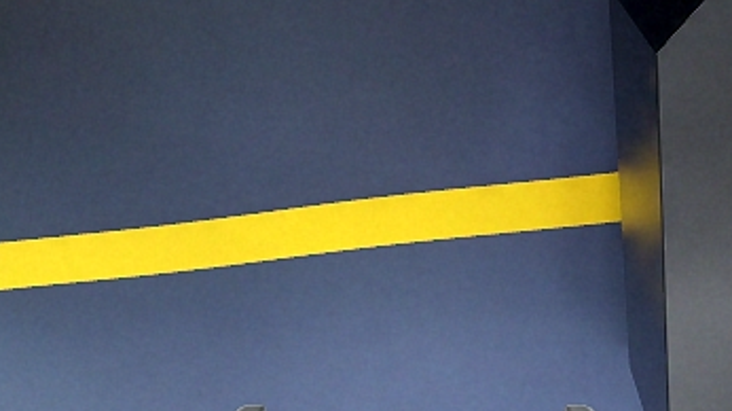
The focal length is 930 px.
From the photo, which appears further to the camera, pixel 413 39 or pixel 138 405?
pixel 138 405

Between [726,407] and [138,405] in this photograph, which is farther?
[138,405]

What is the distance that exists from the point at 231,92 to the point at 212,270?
9.23 inches

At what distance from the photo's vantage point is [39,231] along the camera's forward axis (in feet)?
3.690

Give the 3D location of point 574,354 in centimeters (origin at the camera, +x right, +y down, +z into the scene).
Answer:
(26.6, 19.0, 117.5)

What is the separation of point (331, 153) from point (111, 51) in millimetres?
262

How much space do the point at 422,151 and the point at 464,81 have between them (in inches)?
3.77

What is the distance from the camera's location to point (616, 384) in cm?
119.4

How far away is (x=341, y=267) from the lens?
112.9 centimetres

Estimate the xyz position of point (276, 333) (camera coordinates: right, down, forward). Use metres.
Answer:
(-0.113, 0.161, 1.180)

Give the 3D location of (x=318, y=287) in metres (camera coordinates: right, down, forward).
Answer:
(-0.058, 0.100, 1.144)

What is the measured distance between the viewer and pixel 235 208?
3.600 feet

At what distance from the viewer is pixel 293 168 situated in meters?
1.069

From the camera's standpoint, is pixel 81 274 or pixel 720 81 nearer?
pixel 720 81

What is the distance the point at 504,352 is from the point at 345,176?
31.6cm

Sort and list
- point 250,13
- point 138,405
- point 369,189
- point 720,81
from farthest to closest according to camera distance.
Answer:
point 138,405
point 369,189
point 250,13
point 720,81

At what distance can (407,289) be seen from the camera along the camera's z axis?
1.139 m

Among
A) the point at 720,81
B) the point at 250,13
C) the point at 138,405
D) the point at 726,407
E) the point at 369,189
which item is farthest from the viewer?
the point at 138,405

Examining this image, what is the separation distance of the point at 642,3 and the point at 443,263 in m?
0.426

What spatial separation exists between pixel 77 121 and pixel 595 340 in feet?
2.216

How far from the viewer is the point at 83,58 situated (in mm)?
1018

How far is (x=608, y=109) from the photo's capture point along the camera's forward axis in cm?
101.5

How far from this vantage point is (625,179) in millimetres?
969
